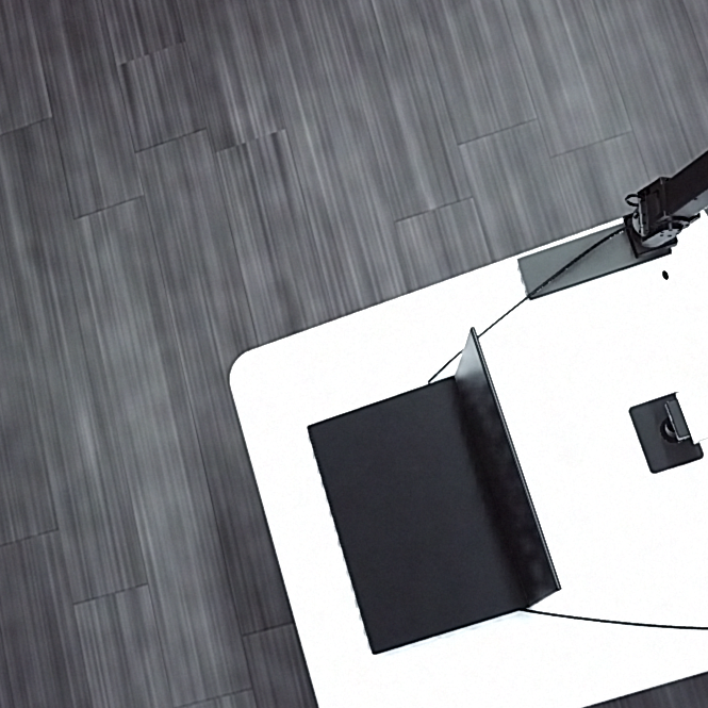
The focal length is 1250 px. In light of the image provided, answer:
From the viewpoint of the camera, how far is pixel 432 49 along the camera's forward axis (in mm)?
2947

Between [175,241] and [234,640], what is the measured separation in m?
0.95

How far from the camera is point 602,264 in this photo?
1.96 metres

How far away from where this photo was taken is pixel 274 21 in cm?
305.6

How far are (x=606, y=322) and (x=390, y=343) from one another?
0.34 metres

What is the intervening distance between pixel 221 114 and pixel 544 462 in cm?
146.8

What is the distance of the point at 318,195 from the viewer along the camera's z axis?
9.627 ft

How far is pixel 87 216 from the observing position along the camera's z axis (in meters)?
3.06

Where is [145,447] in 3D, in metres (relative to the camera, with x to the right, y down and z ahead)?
(-0.488, 0.219, 2.900)

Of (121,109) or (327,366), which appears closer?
(327,366)

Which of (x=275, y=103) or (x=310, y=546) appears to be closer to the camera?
(x=310, y=546)

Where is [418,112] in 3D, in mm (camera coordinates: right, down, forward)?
(151, -564, 2921)

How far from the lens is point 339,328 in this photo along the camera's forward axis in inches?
81.06

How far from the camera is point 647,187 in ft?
6.08

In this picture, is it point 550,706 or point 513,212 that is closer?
point 550,706

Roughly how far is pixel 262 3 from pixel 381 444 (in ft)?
4.95

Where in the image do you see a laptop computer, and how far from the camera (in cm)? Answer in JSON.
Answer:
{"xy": [432, 524], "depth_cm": 193.4}

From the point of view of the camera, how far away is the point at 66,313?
3018mm
